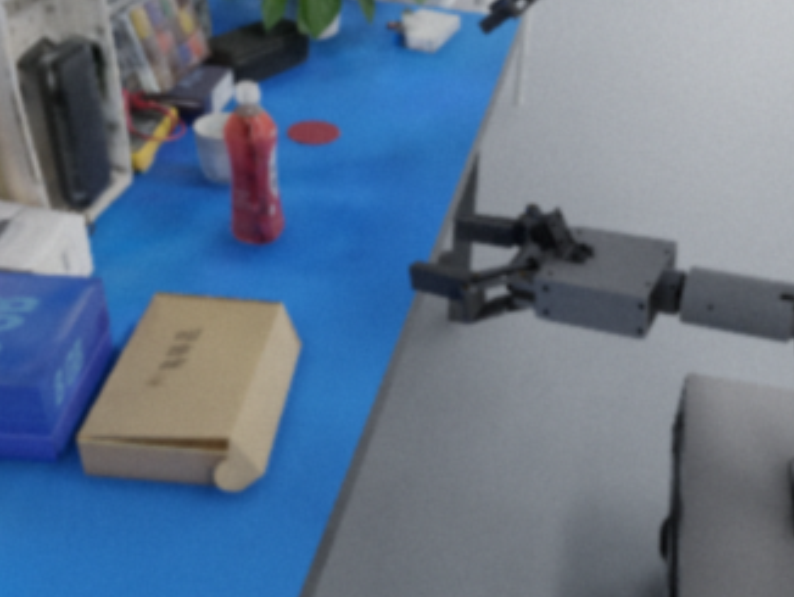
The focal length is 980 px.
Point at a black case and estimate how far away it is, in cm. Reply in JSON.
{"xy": [76, 132], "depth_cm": 129.9}
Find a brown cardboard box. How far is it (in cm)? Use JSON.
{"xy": [215, 422], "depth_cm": 97.9}
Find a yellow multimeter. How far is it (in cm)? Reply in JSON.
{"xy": [142, 147], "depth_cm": 147.9}
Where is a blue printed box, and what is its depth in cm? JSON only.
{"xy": [25, 398], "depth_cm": 95.4}
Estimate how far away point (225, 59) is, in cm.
171.4
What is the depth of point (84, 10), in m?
1.320
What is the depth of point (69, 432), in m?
1.036
